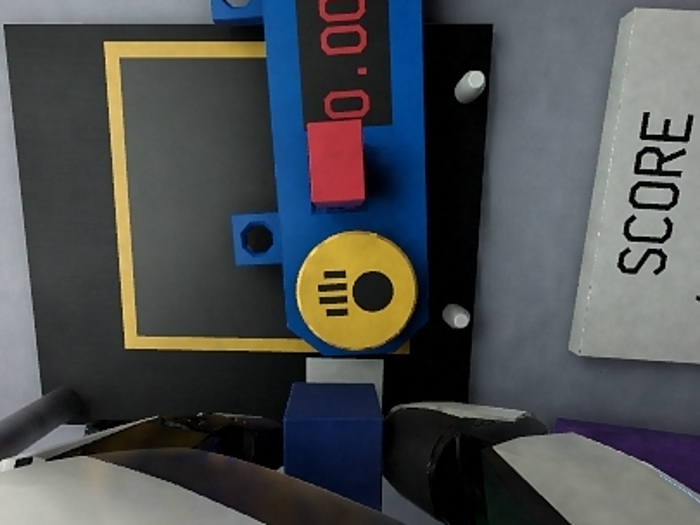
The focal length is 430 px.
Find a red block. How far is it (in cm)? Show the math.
Pixel: (341, 144)
Endpoints: (309, 165), (364, 163)
Apparent size = √((364 − 309)² + (165 − 163)²) = 55 px
Actual size ≈ 1.4 cm
Distance = focal length × actual size ÷ apparent size = 430 × 1.4 ÷ 55 = 10.9 cm
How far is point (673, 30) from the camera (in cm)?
14.2
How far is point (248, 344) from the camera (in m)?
0.167
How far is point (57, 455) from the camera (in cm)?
6.7
